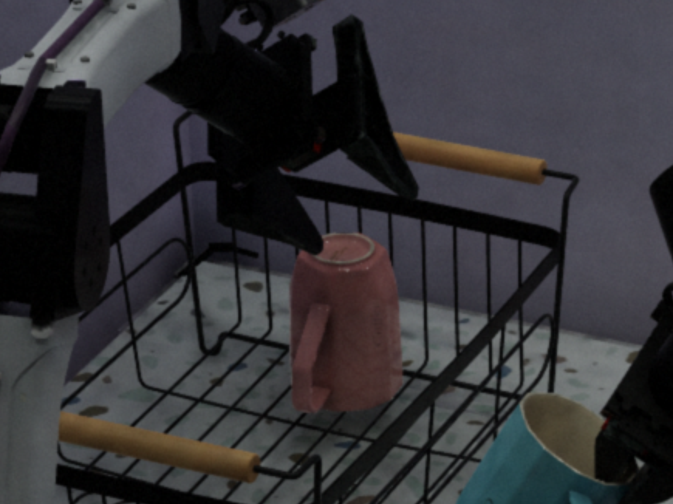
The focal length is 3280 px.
The real-world distance between the black wire dish rack near column 232, row 469 and the pink cup near column 355, row 320 is approximately 0.38 m.
The distance from the camera to the pink cup near column 355, row 320 comes out to 2.33 m.
The z-distance from the camera to the black wire dish rack near column 232, row 469 is 1.97 m.
The range from the camera to the point at column 158, row 112 is 2.58 m.
Going straight from the point at column 183, row 401 to the point at column 276, row 84 covers 0.37 m.
The point at column 183, row 401 has a depth from the camera of 2.44 m.
The depth at the point at column 562, row 127 is 2.48 m.
The direct distance between the point at column 562, row 127 and the point at column 136, row 14 works out to 0.59 m.
